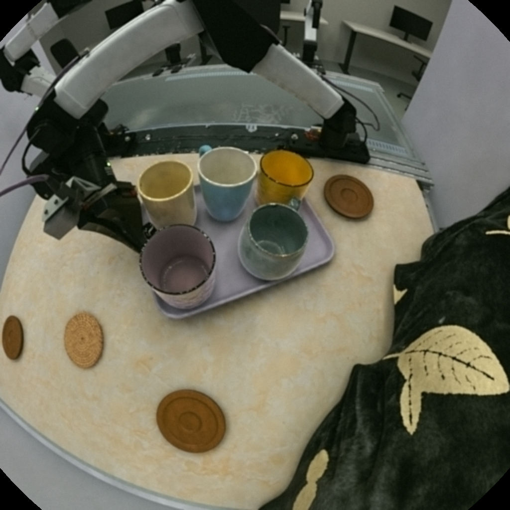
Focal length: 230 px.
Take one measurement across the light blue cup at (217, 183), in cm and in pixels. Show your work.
Real size: about 7.3 cm
Edges: (199, 182), (251, 186)
Apparent size = sqrt((251 - 199)^2 + (186 - 182)^2) = 52 px
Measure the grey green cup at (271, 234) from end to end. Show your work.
Real size: about 10.2 cm
Edges: (264, 204), (282, 277)
Apparent size = sqrt((282 - 264)^2 + (277 - 204)^2) = 75 px
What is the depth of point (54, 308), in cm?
34.4
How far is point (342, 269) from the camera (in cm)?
37.8
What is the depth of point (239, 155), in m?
0.329
